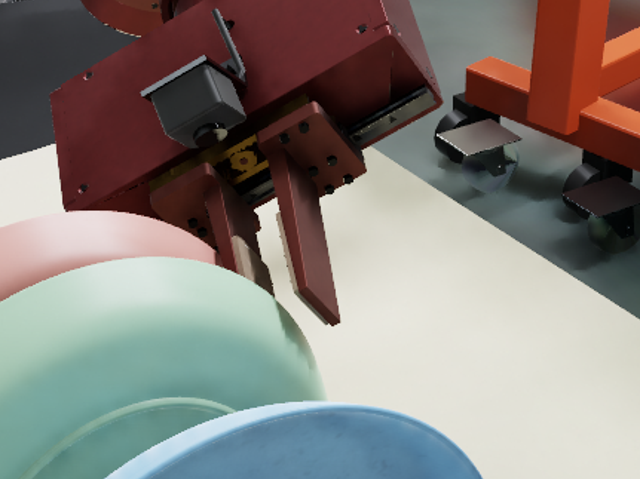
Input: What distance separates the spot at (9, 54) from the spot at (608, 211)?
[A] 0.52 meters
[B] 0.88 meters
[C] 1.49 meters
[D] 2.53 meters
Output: B
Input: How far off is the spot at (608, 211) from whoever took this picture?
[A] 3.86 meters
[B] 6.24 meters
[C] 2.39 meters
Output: C
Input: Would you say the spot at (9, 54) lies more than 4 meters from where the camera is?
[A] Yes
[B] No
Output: B
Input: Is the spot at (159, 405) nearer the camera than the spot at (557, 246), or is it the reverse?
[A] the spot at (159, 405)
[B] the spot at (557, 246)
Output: A
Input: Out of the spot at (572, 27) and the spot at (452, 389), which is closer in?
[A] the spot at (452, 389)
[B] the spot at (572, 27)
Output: A
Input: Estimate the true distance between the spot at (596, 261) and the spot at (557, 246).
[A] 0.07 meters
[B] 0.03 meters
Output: A
